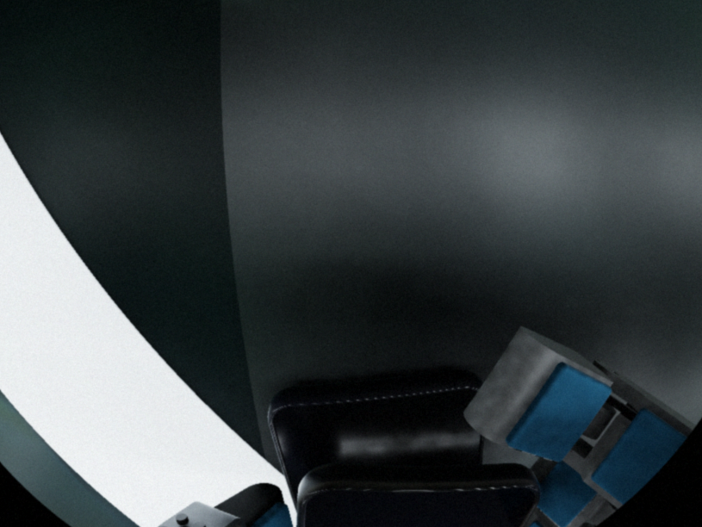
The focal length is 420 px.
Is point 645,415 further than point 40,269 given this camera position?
No

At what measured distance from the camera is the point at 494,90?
0.119 meters

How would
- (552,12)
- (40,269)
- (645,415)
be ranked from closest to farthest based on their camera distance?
1. (645,415)
2. (552,12)
3. (40,269)

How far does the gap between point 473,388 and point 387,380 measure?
0.031 meters

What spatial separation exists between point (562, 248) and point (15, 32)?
221mm

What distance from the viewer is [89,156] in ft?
0.411

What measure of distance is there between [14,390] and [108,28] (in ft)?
0.575

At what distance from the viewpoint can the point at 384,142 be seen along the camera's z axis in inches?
4.92

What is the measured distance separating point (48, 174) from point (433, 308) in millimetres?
150

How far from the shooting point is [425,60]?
4.58 inches

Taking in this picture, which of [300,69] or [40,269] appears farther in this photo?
[40,269]

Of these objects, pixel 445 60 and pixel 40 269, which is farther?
pixel 40 269

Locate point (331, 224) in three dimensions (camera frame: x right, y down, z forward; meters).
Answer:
(-0.006, -0.012, 0.134)

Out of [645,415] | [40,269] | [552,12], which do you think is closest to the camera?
[645,415]

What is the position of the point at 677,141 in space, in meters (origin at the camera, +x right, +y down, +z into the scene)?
(0.124, -0.046, 0.122)

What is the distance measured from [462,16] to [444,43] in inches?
0.44

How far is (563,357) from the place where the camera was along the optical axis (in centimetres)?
8.0

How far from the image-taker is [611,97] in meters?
0.118

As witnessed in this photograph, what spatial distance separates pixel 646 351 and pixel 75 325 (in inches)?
9.56

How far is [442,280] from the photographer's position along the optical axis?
5.52 inches

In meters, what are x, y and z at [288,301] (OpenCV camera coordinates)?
(-0.021, 0.013, 0.143)

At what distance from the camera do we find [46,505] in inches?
7.68

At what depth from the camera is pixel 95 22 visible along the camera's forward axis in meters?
0.110
